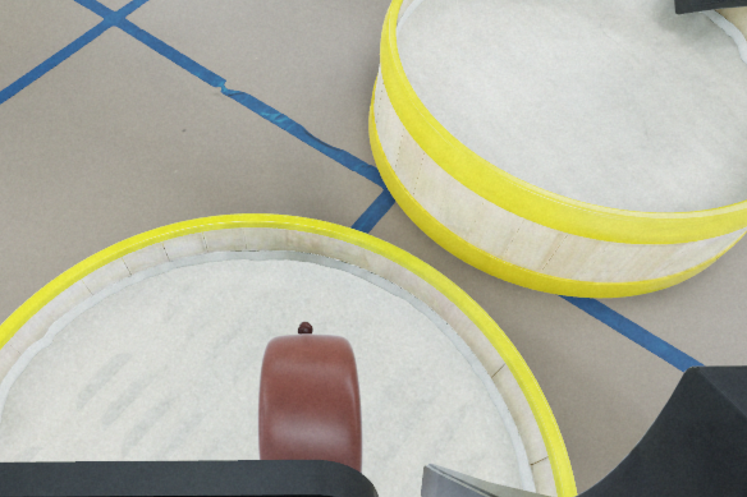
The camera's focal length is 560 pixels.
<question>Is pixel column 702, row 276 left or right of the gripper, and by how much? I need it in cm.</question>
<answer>20.3cm right, approximately.</answer>
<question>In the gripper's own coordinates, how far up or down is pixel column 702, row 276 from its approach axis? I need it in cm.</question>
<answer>Move the gripper 1.9cm down.</answer>
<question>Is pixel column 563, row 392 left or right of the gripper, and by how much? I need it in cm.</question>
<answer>11.7cm right, approximately.</answer>
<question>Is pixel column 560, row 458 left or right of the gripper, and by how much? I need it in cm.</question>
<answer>8.1cm right, approximately.</answer>
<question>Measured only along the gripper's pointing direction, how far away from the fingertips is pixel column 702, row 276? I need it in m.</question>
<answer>Estimated 0.145m.</answer>
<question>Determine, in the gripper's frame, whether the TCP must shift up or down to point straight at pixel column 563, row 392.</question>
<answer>Move down.</answer>
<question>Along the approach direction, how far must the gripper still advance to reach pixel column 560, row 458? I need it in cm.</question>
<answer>It's 2.4cm.</answer>
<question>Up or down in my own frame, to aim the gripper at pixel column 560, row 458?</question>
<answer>Move down.</answer>
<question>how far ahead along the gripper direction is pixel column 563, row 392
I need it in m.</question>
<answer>0.094m ahead.</answer>
